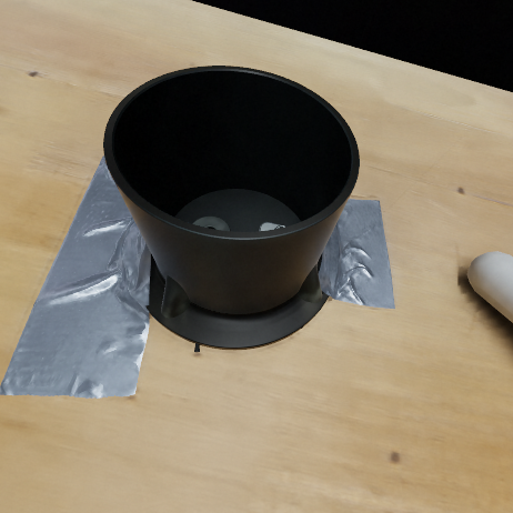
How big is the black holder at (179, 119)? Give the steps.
Physical size: about 11.3 cm
Opposite edges: (207, 65), (283, 339)
Size in pixels = sqrt((283 - 207)^2 + (339 - 65)^2) = 284 px
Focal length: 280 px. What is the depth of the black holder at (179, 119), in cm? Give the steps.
Distance = focal length * physical size / size in pixels = 280 * 11.3 / 284 = 11.1 cm
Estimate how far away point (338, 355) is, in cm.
13.0
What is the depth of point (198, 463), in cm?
10.5
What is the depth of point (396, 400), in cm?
12.5
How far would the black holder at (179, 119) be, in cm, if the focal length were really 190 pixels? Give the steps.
Distance = focal length * physical size / size in pixels = 190 * 11.3 / 284 = 7.6 cm
